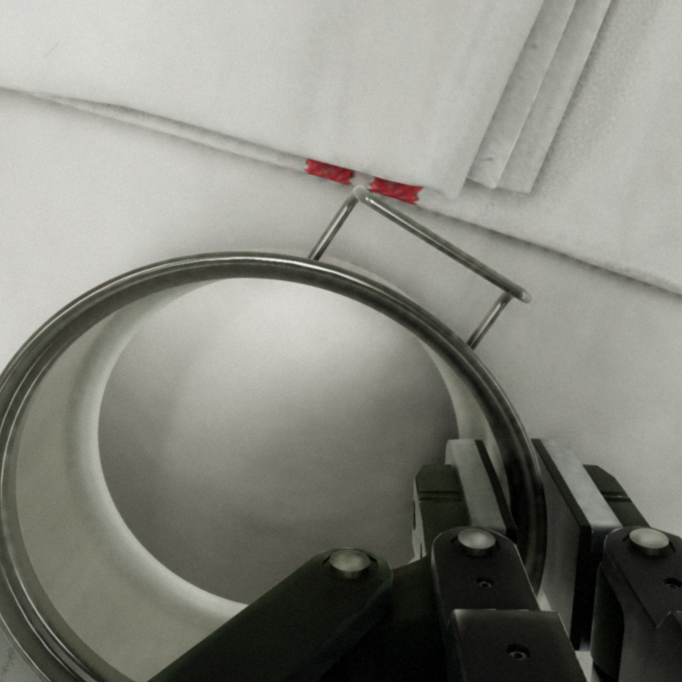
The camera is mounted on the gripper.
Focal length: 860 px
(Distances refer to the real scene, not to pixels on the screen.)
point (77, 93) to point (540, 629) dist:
0.126 m
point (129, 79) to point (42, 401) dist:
0.062 m
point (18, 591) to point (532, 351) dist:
0.117 m
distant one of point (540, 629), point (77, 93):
point (77, 93)
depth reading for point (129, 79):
0.163 m
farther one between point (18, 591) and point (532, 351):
point (532, 351)
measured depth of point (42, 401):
0.157 m
